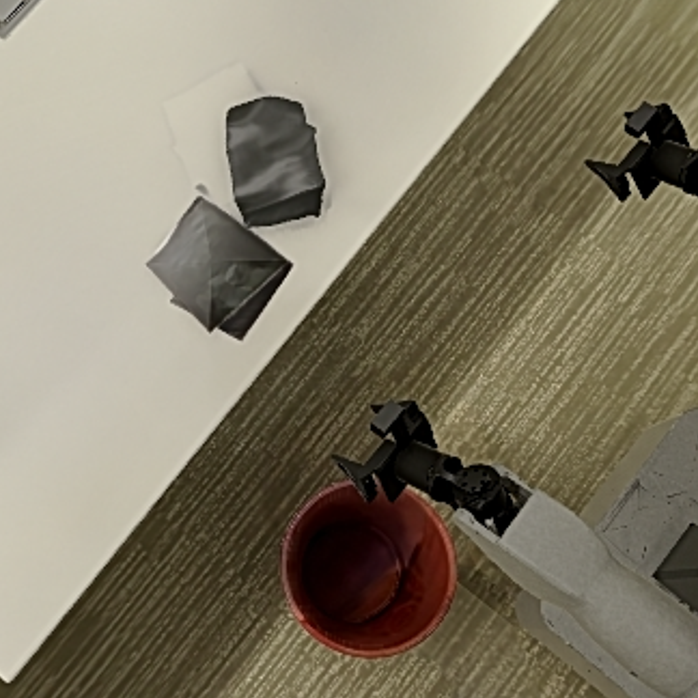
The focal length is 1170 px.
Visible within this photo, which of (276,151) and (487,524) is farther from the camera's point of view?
(276,151)

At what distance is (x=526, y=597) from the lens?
221.8 centimetres

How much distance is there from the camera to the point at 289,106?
1.678 m

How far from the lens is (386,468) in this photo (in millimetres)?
1540

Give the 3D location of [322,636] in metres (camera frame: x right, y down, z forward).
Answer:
(-0.048, 0.485, 2.004)

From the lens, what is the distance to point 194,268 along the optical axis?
163.3 centimetres

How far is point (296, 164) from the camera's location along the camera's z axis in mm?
1640

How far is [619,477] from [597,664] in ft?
1.181

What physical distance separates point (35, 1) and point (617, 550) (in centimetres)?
135.6

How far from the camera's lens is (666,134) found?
169.6 centimetres

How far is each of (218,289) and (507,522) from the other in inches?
19.58

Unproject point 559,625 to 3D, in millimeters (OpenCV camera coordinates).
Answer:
(359, 478, 2101)

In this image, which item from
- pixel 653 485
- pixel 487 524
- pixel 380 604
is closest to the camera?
pixel 487 524

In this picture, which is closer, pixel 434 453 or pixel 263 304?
pixel 434 453

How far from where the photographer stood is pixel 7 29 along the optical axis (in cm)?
168.3

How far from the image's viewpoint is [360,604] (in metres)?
2.309

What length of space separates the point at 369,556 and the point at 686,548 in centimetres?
59.0
